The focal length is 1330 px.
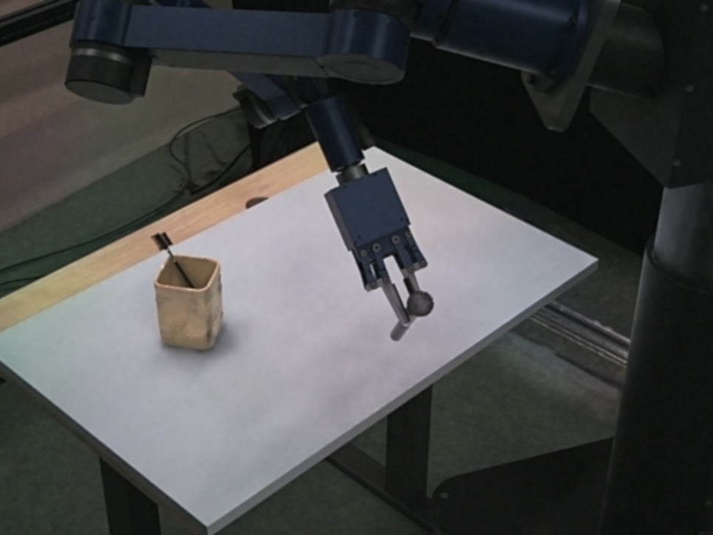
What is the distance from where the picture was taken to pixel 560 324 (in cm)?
304.6

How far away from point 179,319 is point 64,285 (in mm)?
279

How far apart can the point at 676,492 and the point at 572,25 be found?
2.329 ft

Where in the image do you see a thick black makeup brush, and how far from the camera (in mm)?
(425, 301), 1672 mm

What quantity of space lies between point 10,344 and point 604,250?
5.897 ft

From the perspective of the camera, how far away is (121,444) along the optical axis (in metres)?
1.753

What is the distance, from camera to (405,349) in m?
1.918

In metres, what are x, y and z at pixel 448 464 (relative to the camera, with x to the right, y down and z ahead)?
(0.188, 0.399, 2.700)

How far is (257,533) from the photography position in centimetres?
254.3

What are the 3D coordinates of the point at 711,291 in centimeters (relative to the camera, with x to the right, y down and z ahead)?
(41.7, 2.8, 155.5)

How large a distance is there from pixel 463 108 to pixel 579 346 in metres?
0.803

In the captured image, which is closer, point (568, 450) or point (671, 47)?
point (671, 47)

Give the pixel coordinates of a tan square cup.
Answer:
(193, 326)

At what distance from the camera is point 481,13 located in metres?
1.310

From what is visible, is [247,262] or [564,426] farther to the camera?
[564,426]

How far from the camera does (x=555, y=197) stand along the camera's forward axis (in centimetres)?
341.5

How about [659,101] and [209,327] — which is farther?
[209,327]

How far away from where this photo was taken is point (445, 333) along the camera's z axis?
6.397 ft

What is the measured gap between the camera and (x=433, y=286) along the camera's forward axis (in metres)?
2.043
